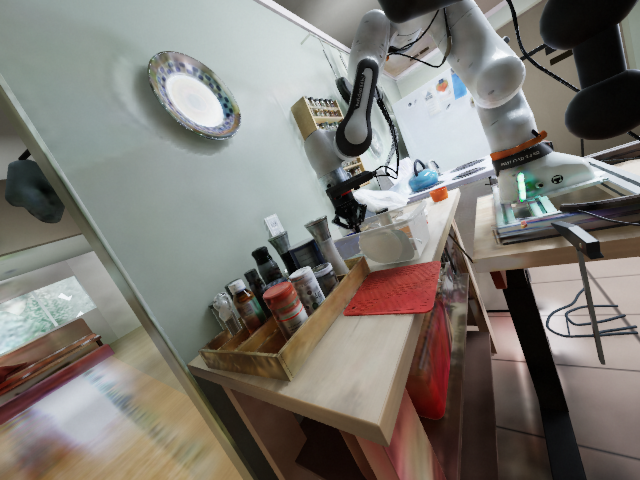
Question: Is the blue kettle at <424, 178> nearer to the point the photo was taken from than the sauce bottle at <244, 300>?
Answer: No

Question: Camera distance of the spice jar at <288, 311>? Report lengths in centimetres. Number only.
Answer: 40.7

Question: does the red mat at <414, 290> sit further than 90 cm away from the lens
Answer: No

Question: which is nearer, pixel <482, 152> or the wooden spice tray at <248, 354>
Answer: wooden spice tray at <248, 354>

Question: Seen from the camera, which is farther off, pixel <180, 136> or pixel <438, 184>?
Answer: pixel <438, 184>

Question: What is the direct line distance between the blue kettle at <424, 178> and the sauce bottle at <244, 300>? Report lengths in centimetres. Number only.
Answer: 141.9

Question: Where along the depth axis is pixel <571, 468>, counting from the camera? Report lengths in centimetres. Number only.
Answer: 68.5

